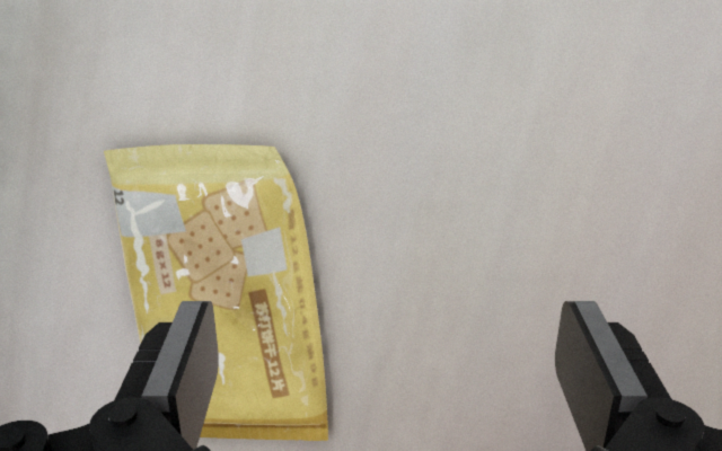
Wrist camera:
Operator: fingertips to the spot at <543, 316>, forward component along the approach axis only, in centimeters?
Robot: 14.5cm
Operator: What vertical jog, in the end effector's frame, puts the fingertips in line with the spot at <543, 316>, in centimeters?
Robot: down: 9.7cm
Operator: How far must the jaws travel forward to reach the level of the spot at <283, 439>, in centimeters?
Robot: 12.9cm
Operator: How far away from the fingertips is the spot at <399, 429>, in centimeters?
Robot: 21.3cm
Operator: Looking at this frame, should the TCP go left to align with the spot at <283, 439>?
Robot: yes
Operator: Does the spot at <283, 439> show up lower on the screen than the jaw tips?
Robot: yes
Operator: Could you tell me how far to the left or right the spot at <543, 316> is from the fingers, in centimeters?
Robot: right: 8.5cm
